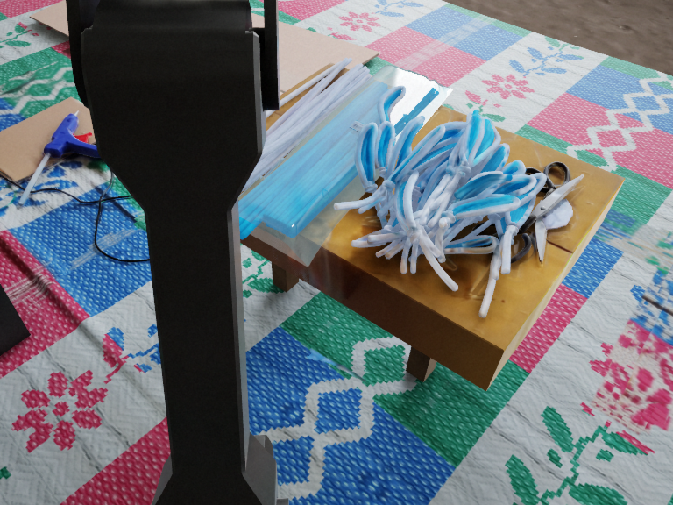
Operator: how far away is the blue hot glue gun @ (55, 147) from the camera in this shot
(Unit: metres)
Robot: 1.026 m
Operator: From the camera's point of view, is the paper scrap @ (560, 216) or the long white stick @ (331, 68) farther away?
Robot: The long white stick
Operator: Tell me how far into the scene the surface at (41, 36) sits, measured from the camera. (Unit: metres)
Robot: 1.360 m
